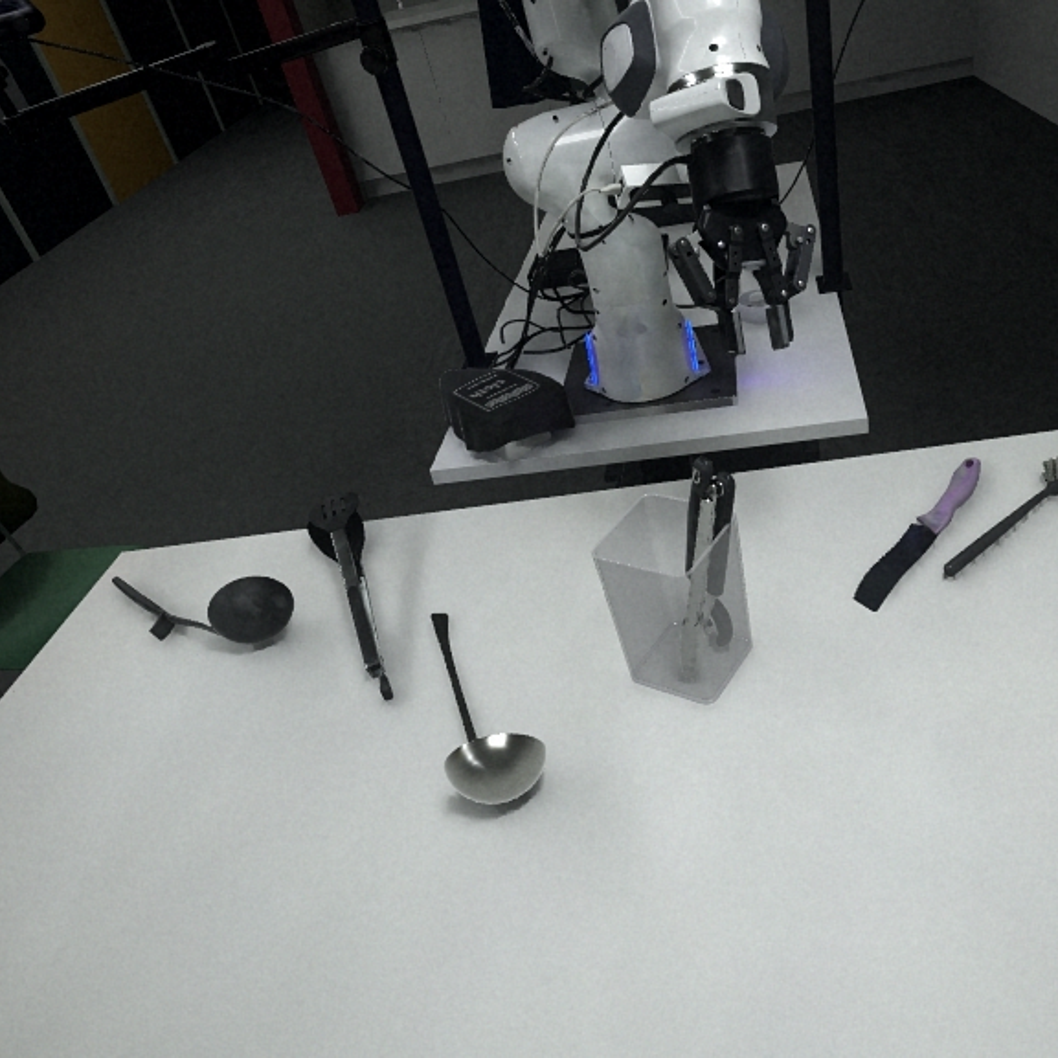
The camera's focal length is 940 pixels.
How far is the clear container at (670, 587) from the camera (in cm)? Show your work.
Actual size ≈ 19.4 cm
Opposite edges: (659, 494), (684, 697)
Size in the image = √((684 - 659)² + (697 - 494)²) = 205 px
Distance from the camera = focal length · actual size / size in the image = 940 · 19.4 / 205 = 89.0 cm
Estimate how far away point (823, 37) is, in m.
1.35
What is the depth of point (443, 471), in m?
1.31
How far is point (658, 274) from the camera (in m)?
1.26
